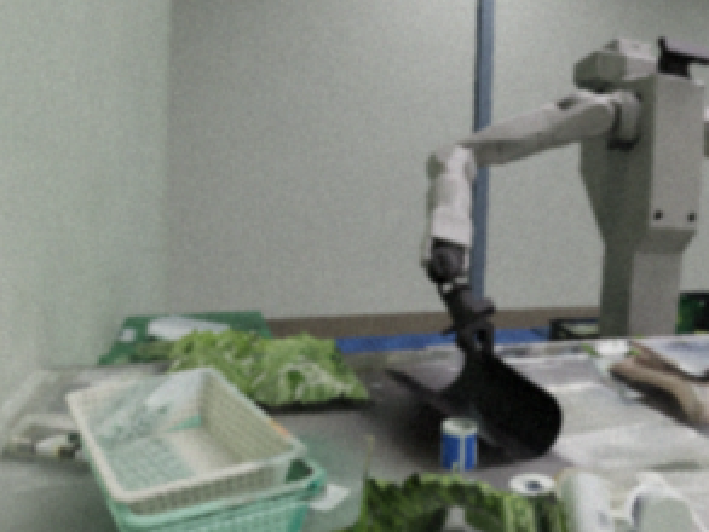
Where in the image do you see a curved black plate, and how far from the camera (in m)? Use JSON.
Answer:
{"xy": [528, 412], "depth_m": 1.101}

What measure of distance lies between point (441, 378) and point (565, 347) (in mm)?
380

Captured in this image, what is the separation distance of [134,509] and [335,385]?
2.073ft

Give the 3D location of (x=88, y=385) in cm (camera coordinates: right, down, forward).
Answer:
(-57.6, 24.1, 134.1)

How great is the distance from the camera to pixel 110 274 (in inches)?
97.39

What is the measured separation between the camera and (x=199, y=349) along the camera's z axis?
1357 millimetres

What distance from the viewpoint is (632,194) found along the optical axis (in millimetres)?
1701

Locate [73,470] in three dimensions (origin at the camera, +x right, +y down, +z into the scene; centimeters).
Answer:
(-45.4, 30.9, 96.4)

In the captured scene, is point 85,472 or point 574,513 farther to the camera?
point 85,472

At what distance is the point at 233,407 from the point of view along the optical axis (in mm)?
926

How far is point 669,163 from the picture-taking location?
162.2 centimetres

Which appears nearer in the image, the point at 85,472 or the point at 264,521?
the point at 264,521

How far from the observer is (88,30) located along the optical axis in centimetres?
193.1

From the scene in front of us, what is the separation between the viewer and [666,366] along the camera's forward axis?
124.7cm

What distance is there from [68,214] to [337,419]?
1067mm

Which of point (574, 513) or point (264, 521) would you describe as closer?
point (574, 513)

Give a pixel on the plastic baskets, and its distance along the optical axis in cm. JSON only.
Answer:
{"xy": [231, 472], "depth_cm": 71.4}

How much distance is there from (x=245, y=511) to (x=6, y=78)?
3.223 feet

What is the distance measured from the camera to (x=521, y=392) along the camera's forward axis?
3.717 feet
